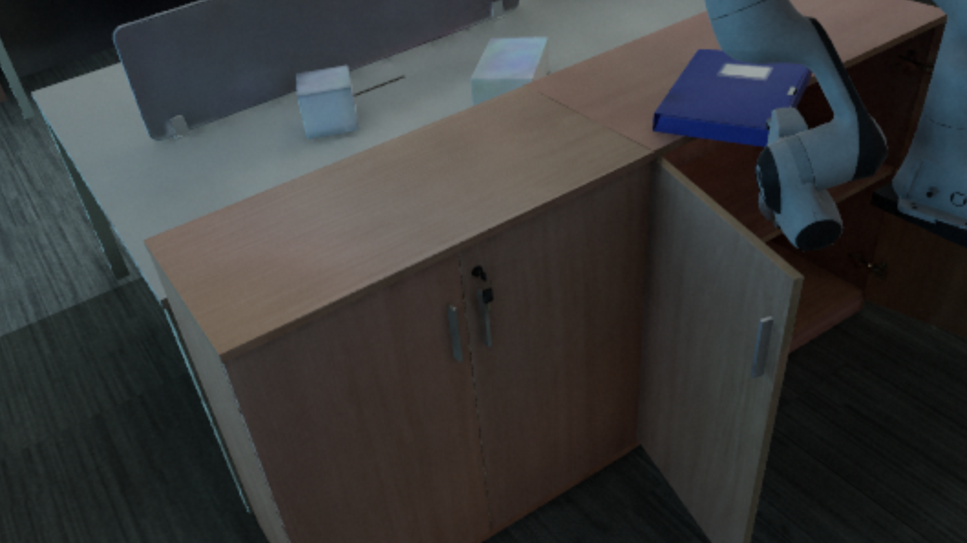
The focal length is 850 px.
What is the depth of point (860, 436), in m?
2.152
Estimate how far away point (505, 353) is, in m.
1.708
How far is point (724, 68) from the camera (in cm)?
176.7
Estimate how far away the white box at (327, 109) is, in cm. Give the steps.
Actual span ~ 17.4 cm
Opposite edges: (320, 69), (332, 134)
Span in the image = sqrt((332 - 320)**2 + (134 - 69)**2) = 66 px
Depth = focal length * actual span / span in the image = 850 * 17.4 / 66 = 224.1 cm
